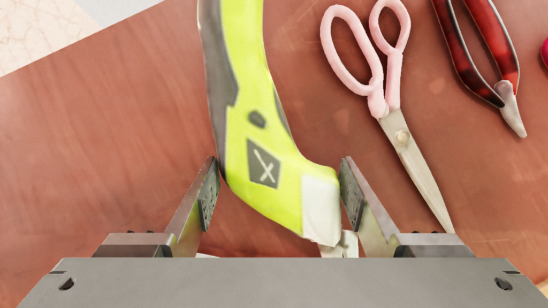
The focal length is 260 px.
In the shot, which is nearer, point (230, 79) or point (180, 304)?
point (180, 304)

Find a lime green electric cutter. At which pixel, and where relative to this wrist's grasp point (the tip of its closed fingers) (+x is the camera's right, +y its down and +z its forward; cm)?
(292, 196), offset (0.8, 1.3, -1.9)

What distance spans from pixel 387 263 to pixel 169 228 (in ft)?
0.291

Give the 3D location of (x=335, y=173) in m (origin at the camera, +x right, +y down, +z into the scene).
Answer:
(0.040, 0.013, 0.171)

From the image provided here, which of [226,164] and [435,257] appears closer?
[435,257]

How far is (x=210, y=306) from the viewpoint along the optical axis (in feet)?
0.247

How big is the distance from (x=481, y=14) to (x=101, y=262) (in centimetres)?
29.9

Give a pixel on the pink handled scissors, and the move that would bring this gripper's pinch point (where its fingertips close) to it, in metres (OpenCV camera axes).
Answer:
(379, 105), offset (0.082, -0.052, 0.033)

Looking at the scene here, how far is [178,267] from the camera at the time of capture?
0.087 metres

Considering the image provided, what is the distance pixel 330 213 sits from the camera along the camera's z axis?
162 mm

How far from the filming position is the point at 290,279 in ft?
0.272

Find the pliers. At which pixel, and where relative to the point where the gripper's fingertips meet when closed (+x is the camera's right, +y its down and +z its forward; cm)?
(469,76), offset (15.5, -7.6, 3.3)

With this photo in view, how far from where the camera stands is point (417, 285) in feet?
0.266

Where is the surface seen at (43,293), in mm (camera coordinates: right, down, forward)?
(-70, 42, 79)

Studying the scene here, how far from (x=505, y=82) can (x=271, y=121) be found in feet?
0.658

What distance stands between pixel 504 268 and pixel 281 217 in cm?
11.0

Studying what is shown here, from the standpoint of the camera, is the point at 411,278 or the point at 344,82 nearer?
the point at 411,278

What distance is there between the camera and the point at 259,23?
0.170 m

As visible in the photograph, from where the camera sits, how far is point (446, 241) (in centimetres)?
10.1

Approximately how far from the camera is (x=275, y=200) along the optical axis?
0.532 feet
